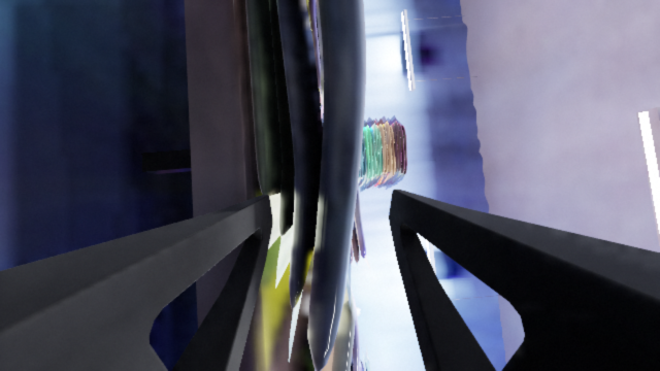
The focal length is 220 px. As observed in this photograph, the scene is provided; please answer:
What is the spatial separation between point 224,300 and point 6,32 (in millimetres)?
383

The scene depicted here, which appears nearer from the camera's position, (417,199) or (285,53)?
(417,199)

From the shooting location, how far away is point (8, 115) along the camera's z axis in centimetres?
22.2

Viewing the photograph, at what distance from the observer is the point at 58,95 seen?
266 mm

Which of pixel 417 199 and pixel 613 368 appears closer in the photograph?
pixel 613 368

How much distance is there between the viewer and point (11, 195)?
220mm

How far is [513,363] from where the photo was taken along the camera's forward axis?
0.033 metres

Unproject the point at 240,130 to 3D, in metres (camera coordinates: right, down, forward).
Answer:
(-0.044, -0.027, 0.110)

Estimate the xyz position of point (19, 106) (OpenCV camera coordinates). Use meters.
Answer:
(-0.319, -0.081, 0.230)

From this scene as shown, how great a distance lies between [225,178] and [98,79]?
37.4 centimetres

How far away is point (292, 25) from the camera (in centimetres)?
11.7

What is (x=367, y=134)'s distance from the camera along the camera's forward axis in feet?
3.224

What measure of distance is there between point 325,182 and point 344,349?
0.115m

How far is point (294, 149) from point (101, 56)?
16.12 inches

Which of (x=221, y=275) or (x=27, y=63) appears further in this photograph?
(x=27, y=63)

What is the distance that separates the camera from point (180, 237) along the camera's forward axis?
41mm

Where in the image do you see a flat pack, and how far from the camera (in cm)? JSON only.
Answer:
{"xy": [349, 135], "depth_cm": 9.1}

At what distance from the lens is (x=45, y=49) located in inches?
10.13
